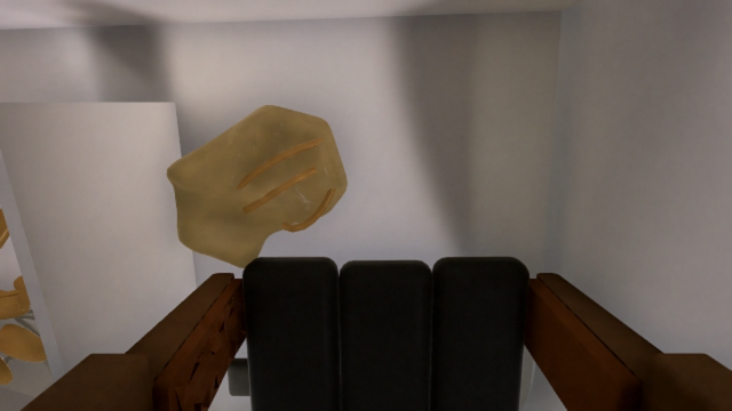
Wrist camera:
> Now determine: the point at (490,410) or the point at (76,389), which is farther from the camera? Tell me briefly.
I think the point at (490,410).
> Between the point at (76,389) and the black rounded slab near (476,299), how far is it? Round it. Tell me briefly.
Roughly 6 cm in a straight line.
> Distance of the point at (530,227) from the lens? Round it. Tell me briefly.
Estimated at 9 cm.
> Find the distance between the black rounded slab near (476,299) and the camera. Round it. Tell me briefly.
It's roughly 8 cm from the lens.
> Length of the straight line joining the point at (637,284) and the point at (490,410)? Round it. Tell me briefly.
Estimated: 4 cm.
> For this image, determine the depth of the point at (257,0). Round it. Tell me briefly.
7 cm or so.
